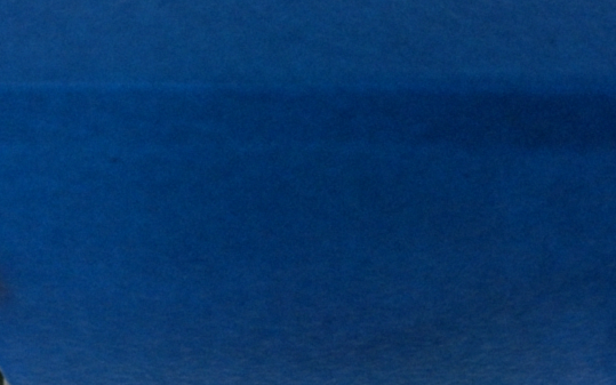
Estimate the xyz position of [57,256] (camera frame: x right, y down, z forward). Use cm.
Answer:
(-1.5, 0.4, 4.6)

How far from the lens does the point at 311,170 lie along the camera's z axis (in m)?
0.041

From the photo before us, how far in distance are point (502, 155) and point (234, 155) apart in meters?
0.014

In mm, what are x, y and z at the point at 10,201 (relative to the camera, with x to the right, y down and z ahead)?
(-16, 0, 42)

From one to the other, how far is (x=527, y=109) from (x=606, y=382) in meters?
0.032

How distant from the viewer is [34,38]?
0.037 m

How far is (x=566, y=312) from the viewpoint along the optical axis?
53 millimetres

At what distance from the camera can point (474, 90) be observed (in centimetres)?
3.7

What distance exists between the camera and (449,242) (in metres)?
0.046

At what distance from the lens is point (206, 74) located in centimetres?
3.6

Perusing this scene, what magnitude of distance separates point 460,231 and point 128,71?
2.1 centimetres

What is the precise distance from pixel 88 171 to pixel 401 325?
0.079ft

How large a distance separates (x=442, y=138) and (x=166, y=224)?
0.053 ft

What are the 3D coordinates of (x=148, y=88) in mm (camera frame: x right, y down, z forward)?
(-7, -5, 36)

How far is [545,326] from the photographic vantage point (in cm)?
5.4

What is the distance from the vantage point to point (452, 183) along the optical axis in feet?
0.138

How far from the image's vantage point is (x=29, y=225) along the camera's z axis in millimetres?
44
